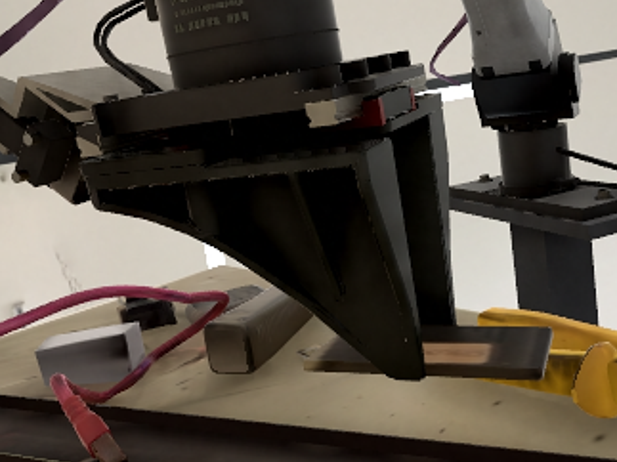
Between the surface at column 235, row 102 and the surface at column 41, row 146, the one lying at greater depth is the surface at column 41, row 146.
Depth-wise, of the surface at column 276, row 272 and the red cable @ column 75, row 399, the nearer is the surface at column 276, row 272.
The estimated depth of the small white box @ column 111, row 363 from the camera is 15.6 inches.
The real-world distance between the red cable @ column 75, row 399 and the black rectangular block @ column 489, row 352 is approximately 6.6 inches.
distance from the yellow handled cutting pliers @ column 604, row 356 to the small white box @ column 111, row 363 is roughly 10.0 inches
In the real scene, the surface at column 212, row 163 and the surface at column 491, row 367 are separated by 4.1 inches, point to point.
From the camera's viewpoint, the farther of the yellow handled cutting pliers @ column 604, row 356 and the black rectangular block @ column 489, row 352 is the yellow handled cutting pliers.
